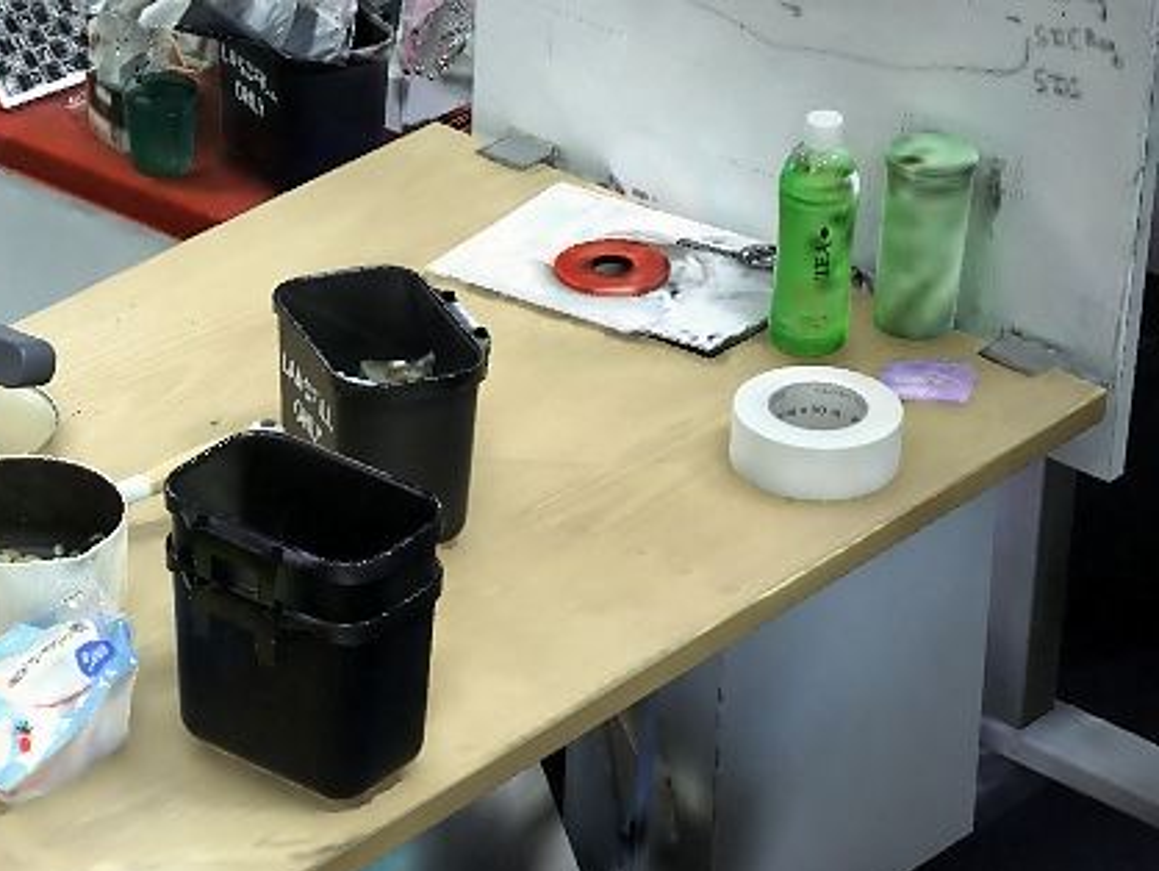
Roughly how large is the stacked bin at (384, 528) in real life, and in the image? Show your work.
Physical size ≈ 20.4 cm
Edges: (169, 474), (429, 581)
Apparent size = √((429 − 169)² + (581 − 474)²) = 281 px
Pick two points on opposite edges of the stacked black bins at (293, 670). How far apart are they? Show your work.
Physical size ≈ 18.4 cm
Edges: (177, 660), (429, 683)
Apparent size = √((429 − 177)² + (683 − 660)²) = 253 px
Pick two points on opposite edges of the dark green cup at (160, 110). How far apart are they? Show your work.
Physical size ≈ 10.5 cm
Edges: (160, 72), (160, 176)
Apparent size = 176 − 72 = 104 px
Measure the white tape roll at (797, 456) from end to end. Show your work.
Physical size ≈ 13.2 cm
Edges: (732, 427), (900, 439)
Apparent size = √((900 − 732)² + (439 − 427)²) = 168 px
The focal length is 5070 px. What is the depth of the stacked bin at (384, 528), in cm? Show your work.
Depth = focal length × physical size / apparent size = 5070 × 20.4 / 281 = 368.1 cm
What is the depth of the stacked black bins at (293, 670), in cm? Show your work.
Depth = focal length × physical size / apparent size = 5070 × 18.4 / 253 = 368.7 cm
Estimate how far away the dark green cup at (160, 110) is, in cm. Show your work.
Depth = focal length × physical size / apparent size = 5070 × 10.5 / 104 = 511.9 cm
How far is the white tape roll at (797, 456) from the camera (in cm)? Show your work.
Depth = focal length × physical size / apparent size = 5070 × 13.2 / 168 = 398.4 cm
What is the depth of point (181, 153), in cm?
489.0
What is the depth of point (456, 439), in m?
3.88
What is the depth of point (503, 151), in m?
4.54
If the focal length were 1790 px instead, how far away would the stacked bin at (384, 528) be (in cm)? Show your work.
Depth = focal length × physical size / apparent size = 1790 × 20.4 / 281 = 130.0 cm
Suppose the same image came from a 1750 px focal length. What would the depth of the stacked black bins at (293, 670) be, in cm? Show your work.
Depth = focal length × physical size / apparent size = 1750 × 18.4 / 253 = 127.3 cm
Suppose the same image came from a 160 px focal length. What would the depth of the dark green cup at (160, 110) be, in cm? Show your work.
Depth = focal length × physical size / apparent size = 160 × 10.5 / 104 = 16.2 cm
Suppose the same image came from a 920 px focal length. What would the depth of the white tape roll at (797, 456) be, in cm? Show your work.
Depth = focal length × physical size / apparent size = 920 × 13.2 / 168 = 72.3 cm
